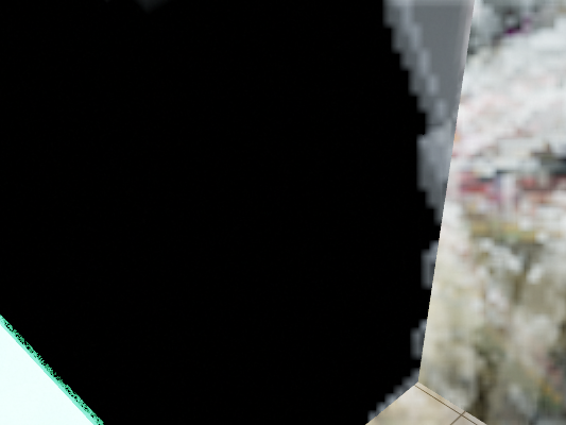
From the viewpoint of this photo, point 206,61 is one hundred fifty-nine centimetres away.
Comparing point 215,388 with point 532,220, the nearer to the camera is point 215,388.
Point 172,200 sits one hundred eighty-six centimetres from the camera.
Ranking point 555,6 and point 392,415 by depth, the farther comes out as point 392,415.
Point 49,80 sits two hundred twenty centimetres from the camera.
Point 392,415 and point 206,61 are two hundred four centimetres apart.
